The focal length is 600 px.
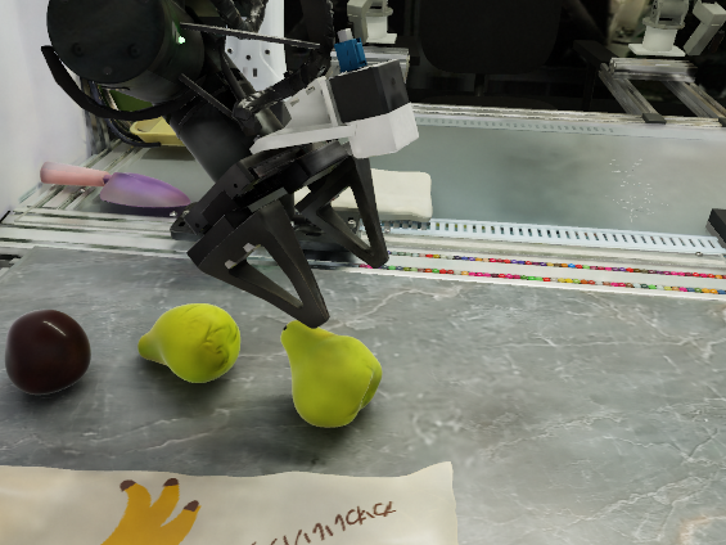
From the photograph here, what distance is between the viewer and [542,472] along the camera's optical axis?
417 millimetres

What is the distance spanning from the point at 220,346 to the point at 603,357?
324 millimetres

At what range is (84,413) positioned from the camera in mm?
462

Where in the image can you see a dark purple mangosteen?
(37, 347)

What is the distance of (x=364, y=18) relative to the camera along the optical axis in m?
1.094

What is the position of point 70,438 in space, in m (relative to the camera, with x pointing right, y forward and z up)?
(-0.211, 0.442, -0.120)

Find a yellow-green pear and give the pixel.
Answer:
[195,336]

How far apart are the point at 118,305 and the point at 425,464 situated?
1.089 ft

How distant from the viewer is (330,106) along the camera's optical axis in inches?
12.71

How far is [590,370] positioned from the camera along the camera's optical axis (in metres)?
0.503

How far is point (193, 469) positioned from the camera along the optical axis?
419 millimetres

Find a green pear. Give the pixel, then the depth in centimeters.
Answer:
(342,390), 41.8 centimeters

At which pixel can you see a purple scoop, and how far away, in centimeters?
(148, 188), 74.5 centimeters

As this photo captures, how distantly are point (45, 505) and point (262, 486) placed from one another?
0.117m

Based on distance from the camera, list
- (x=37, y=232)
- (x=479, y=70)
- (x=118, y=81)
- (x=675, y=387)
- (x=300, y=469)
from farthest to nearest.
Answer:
(x=479, y=70) → (x=37, y=232) → (x=675, y=387) → (x=300, y=469) → (x=118, y=81)

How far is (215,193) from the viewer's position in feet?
1.129

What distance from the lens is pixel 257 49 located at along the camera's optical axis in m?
0.546

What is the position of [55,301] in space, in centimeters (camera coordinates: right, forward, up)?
(-29.1, 58.0, -2.7)

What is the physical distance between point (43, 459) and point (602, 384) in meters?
0.426

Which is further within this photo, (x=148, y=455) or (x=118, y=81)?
(x=148, y=455)
